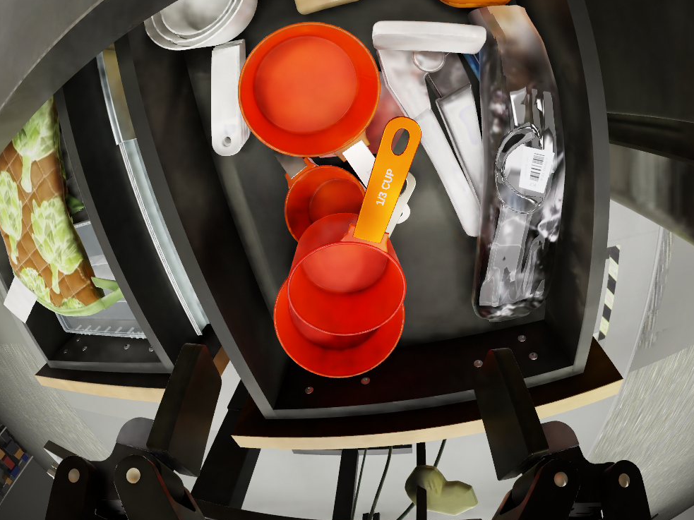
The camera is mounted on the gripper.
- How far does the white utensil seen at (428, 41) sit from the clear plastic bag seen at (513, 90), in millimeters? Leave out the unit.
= 56
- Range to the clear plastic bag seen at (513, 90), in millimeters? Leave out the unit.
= 152
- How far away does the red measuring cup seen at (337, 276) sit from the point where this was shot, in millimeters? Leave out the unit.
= 211
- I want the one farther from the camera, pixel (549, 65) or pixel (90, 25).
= pixel (549, 65)
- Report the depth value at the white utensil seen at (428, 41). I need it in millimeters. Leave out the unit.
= 145
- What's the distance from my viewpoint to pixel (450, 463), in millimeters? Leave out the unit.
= 1517
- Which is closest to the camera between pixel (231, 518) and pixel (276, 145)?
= pixel (276, 145)
